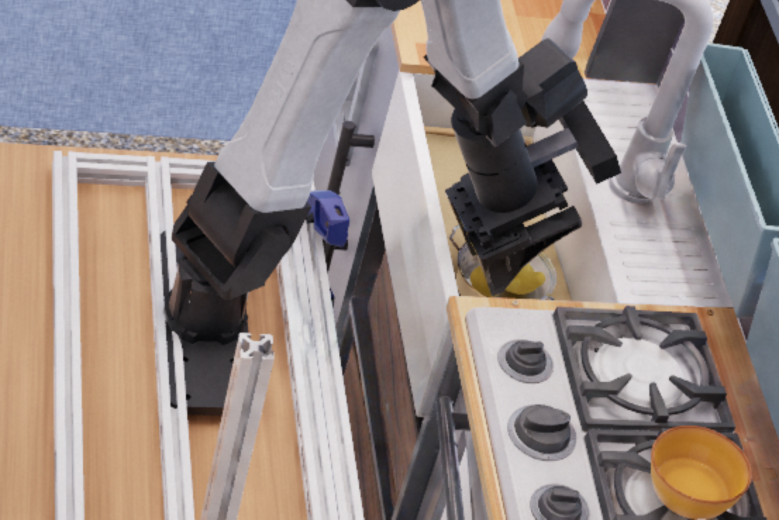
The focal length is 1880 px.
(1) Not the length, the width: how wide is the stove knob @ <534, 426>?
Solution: 5cm
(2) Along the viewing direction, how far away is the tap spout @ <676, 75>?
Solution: 173cm
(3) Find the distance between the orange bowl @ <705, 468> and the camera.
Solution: 154cm
